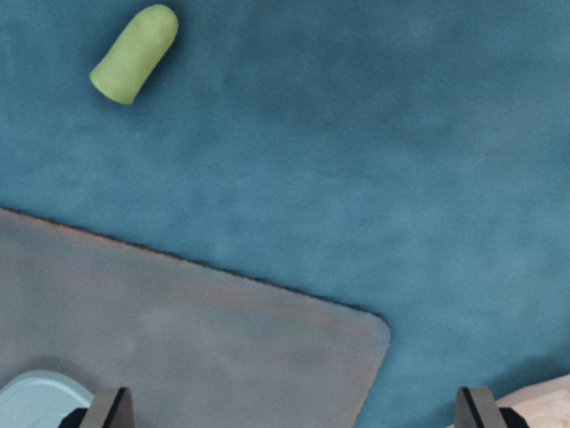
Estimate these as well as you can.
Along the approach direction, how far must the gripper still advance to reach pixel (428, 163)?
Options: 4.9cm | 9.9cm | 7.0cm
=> 9.9cm
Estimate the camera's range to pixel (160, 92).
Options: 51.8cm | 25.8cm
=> 25.8cm
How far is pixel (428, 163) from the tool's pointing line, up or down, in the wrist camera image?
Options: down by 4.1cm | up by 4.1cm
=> up by 4.1cm
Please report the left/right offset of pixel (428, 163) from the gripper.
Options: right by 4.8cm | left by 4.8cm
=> right by 4.8cm
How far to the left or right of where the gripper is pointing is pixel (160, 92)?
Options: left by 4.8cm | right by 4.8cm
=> left by 4.8cm
